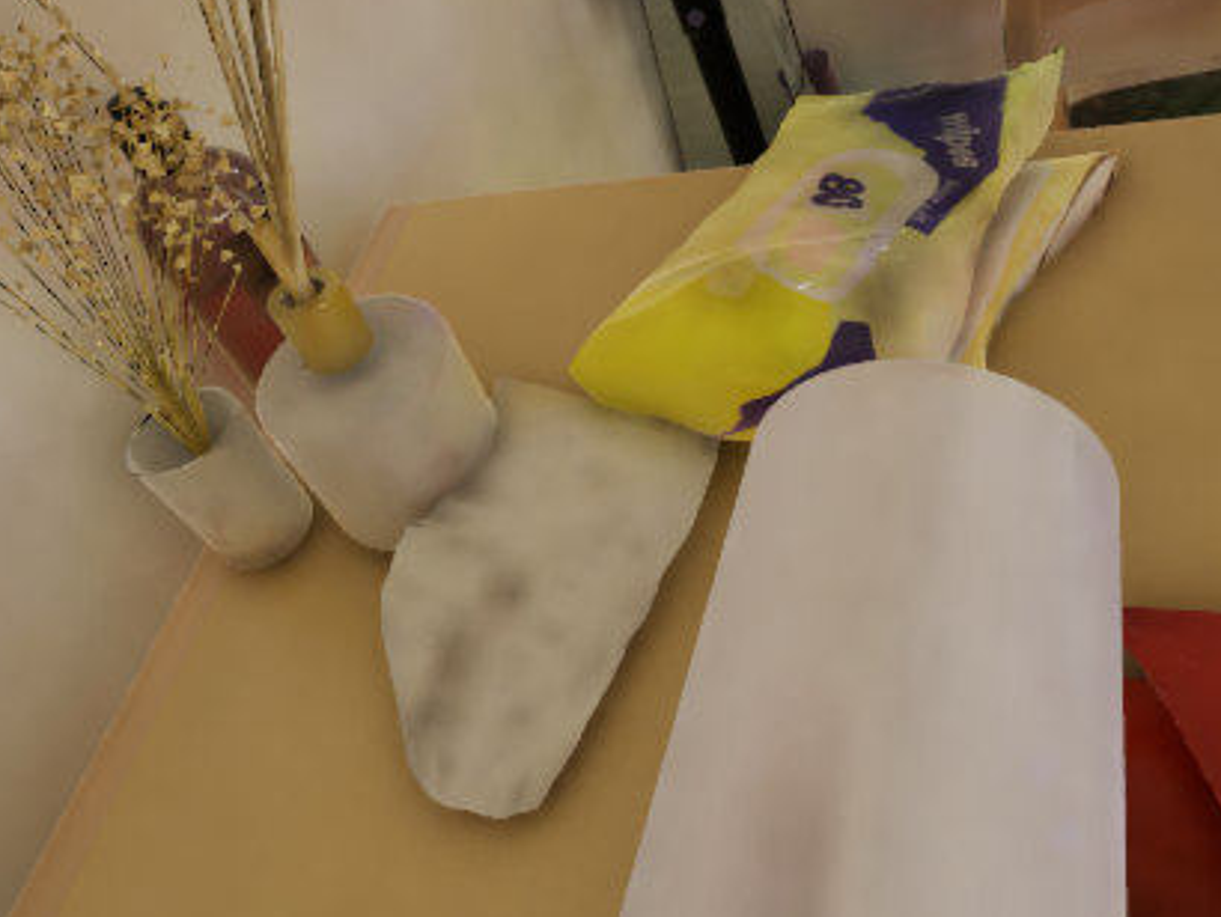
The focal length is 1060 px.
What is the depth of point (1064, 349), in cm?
41.1
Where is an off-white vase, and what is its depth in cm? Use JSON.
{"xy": [338, 421], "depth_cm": 37.0}
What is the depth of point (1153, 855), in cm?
26.8
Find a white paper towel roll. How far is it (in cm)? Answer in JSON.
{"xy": [888, 754], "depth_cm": 20.8}
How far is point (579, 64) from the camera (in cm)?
97.2
